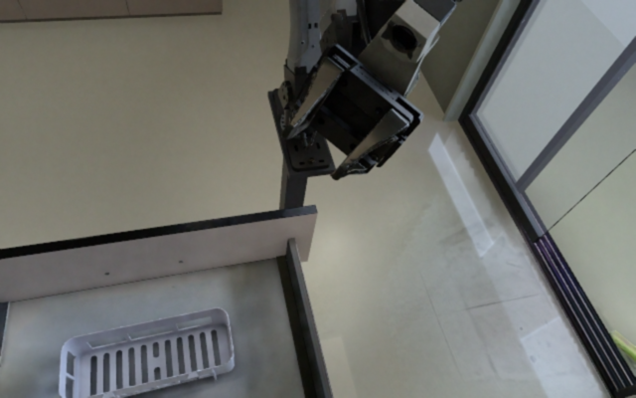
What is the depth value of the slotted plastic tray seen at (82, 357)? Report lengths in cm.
74 cm
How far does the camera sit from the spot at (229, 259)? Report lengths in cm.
85 cm
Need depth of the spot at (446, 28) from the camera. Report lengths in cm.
202 cm
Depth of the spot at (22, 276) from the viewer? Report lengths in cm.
73 cm
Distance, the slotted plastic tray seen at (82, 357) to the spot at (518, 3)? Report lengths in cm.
175 cm
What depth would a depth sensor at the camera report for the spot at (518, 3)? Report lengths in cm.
162 cm
